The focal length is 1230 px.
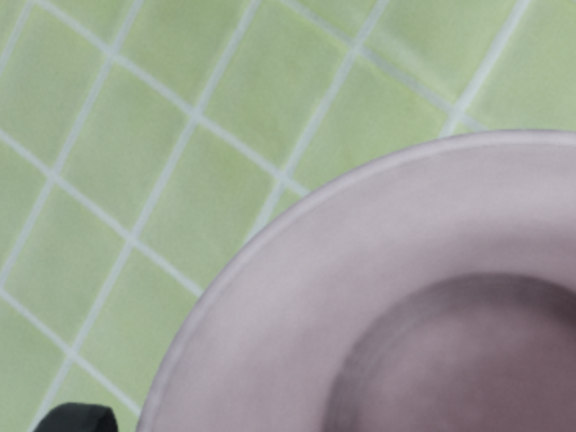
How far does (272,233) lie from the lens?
0.116 m

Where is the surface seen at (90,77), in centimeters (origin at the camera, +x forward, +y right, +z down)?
(43.4, -6.7, -4.8)

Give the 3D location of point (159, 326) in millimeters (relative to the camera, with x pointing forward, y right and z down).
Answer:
(423, -42, 37)

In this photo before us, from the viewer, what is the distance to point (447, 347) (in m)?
0.191

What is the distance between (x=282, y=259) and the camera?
0.124 metres

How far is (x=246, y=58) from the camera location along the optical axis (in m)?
0.402

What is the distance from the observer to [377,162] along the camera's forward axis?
0.378 ft

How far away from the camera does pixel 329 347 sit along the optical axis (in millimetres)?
177

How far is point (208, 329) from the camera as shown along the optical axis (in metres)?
0.120

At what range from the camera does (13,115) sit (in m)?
0.452

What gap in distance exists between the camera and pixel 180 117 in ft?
1.365
